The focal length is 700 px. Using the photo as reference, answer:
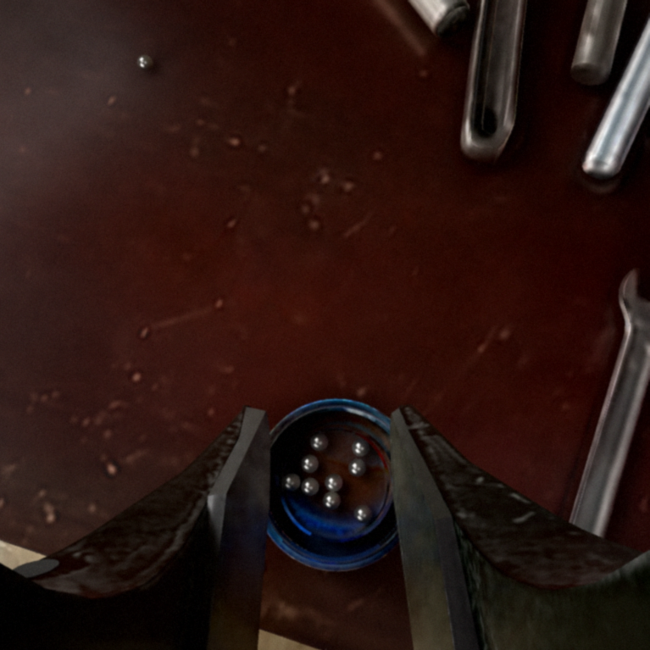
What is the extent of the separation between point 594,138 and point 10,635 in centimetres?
20.1

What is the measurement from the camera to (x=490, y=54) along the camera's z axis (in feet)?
0.68

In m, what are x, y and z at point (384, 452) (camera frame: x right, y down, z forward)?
(0.016, 0.034, 0.187)

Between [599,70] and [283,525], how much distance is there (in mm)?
159

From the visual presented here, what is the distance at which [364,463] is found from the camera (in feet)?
0.61

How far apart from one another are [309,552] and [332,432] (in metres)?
0.03

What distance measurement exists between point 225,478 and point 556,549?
0.05 meters

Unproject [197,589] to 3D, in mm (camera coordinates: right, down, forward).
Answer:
(-16, 32, 85)

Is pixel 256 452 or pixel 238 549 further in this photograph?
pixel 256 452

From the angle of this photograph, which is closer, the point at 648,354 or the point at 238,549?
the point at 238,549

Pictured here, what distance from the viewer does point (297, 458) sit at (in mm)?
190

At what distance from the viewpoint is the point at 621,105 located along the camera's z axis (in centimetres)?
19.9

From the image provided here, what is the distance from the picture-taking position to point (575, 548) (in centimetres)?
7.1

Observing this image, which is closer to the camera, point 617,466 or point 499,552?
point 499,552

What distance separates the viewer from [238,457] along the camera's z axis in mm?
109

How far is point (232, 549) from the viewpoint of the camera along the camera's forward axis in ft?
0.32

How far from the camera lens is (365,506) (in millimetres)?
184
